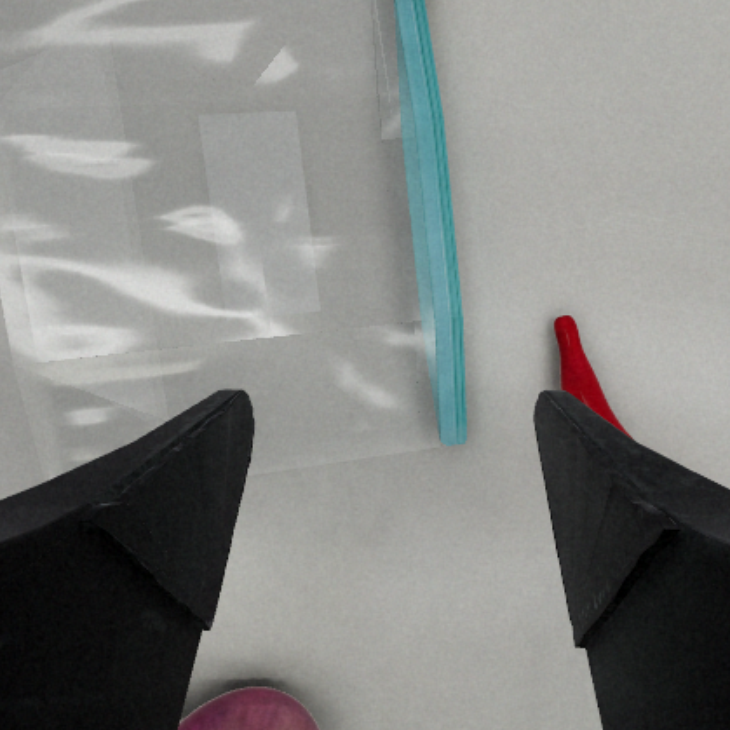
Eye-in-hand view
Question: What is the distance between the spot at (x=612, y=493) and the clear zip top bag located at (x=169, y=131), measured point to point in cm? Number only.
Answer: 24.0

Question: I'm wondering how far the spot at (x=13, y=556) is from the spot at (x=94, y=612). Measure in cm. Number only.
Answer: 2.1

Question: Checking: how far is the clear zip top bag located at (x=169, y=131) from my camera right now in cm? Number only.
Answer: 27.2

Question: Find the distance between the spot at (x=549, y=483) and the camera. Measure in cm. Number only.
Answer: 13.6

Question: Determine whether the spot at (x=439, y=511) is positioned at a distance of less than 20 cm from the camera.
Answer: No

